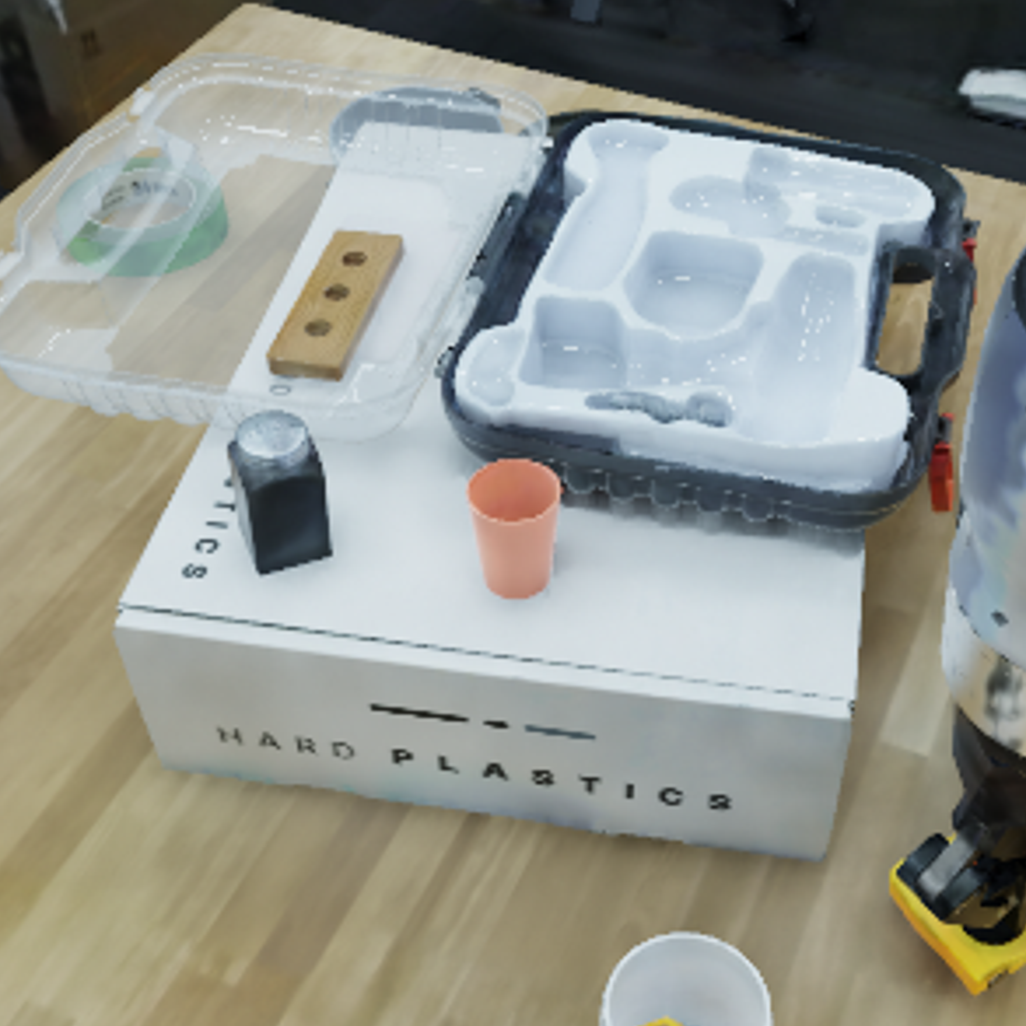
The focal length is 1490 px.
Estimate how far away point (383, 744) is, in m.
0.687
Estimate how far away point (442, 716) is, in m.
0.662
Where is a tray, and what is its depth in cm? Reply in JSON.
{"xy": [667, 313], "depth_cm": 77.0}
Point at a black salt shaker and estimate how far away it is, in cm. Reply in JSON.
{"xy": [274, 520], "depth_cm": 64.5}
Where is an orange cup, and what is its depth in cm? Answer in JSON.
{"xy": [516, 558], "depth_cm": 63.8}
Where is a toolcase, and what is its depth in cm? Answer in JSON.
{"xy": [404, 152], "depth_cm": 89.3}
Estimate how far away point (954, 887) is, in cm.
55.2
